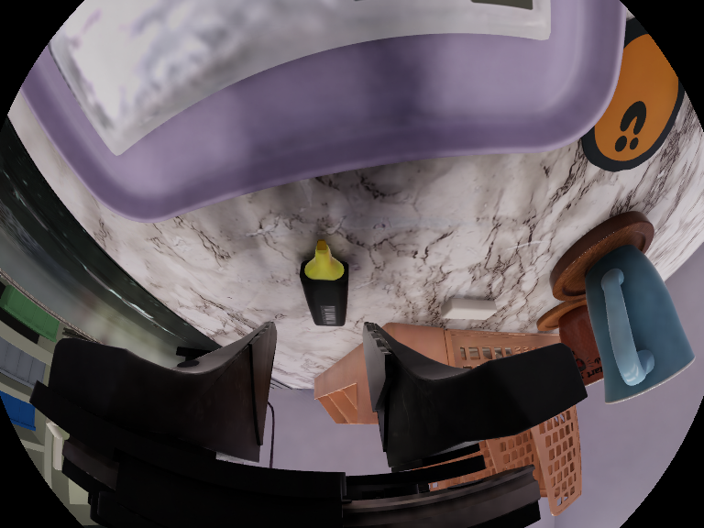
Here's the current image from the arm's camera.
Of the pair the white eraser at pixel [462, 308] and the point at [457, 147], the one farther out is the white eraser at pixel [462, 308].
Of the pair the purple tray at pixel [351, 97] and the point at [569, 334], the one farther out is the point at [569, 334].
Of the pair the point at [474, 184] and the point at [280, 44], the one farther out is the point at [474, 184].
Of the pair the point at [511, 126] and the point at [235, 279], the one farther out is the point at [235, 279].
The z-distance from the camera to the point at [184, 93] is 0.060 metres.
